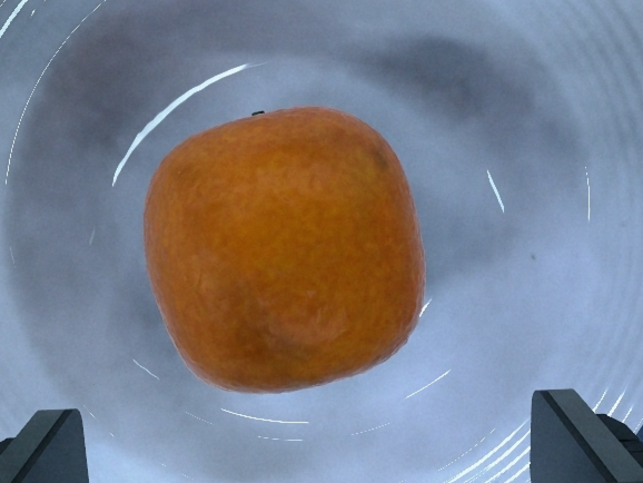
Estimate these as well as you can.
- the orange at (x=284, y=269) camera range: 170 mm.
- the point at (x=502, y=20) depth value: 200 mm.
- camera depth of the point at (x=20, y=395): 219 mm.
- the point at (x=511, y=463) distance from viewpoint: 225 mm.
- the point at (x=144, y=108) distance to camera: 228 mm.
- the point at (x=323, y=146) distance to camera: 176 mm.
